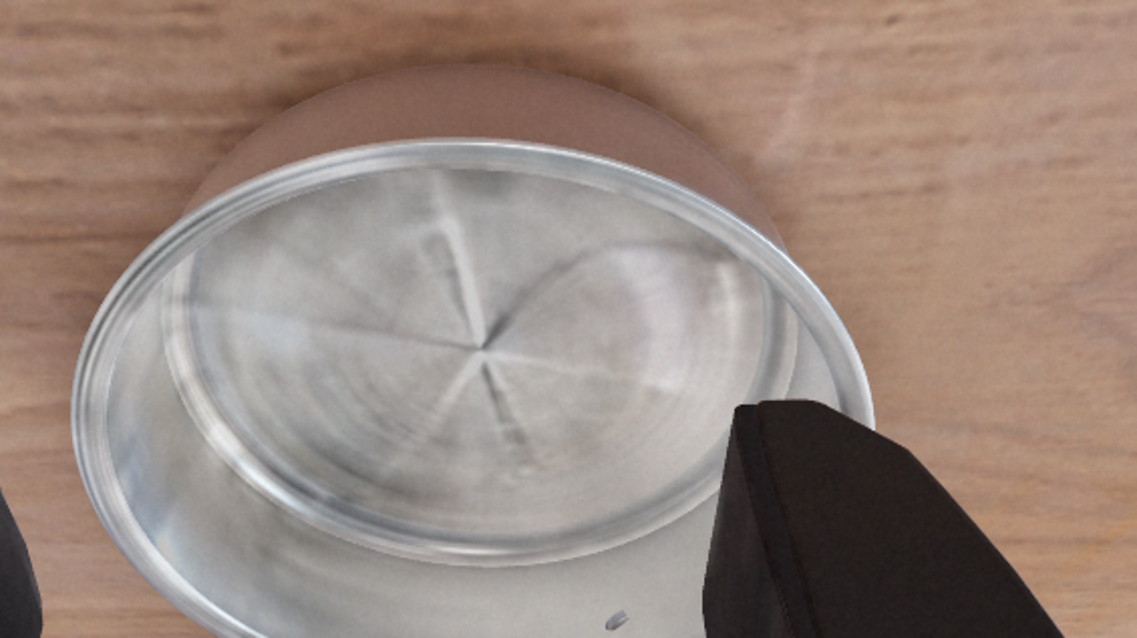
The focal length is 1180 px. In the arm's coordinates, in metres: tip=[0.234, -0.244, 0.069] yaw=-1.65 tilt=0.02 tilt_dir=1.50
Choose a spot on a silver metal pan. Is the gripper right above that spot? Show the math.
Silver metal pan: at (490, 447)
Spot straight below the gripper: (427, 73)
Gap right in the image ≈ 0.007 m
Gap up in the image ≈ -0.063 m
Image right, in the arm's axes = (cos(yaw), sin(yaw)) = (cos(-1.65), sin(-1.65)) = (-0.079, -0.997)
Image up, in the arm's axes = (-sin(yaw), cos(yaw)) = (0.997, -0.079)
Move = gap right × image right + gap up × image up = 0.007 × (-0.079, -0.997) + (-0.063) × (0.997, -0.079) = (-0.063, -0.002) m
Goal = tip + move = (0.234, -0.244) + (-0.063, -0.002) = (0.171, -0.246) m
Distance to move = √((-0.063)² + (-0.002)²) = 0.063 m
Lined up (within 0.02 m)? 0.063 ≥ 0.02, so no
